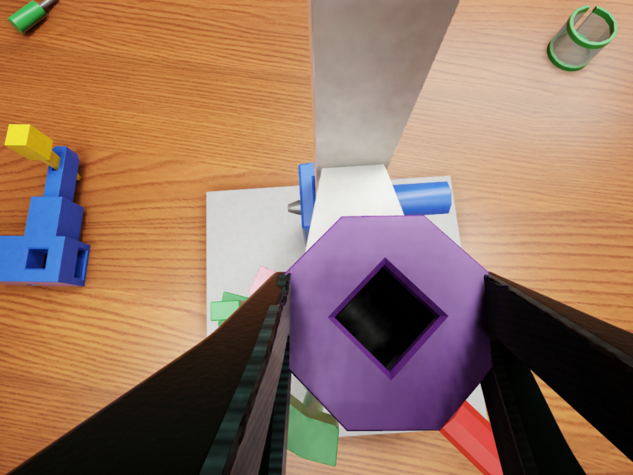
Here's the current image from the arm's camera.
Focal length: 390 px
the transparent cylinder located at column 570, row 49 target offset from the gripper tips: right: 20.2 centimeters; up: 2.1 centimeters; forward: 29.8 centimeters
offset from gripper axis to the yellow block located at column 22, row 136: left: 21.5 centimeters; down: 2.2 centimeters
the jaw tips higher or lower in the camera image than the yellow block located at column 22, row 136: lower
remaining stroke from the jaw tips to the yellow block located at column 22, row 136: 19.4 centimeters
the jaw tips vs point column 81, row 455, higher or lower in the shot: higher
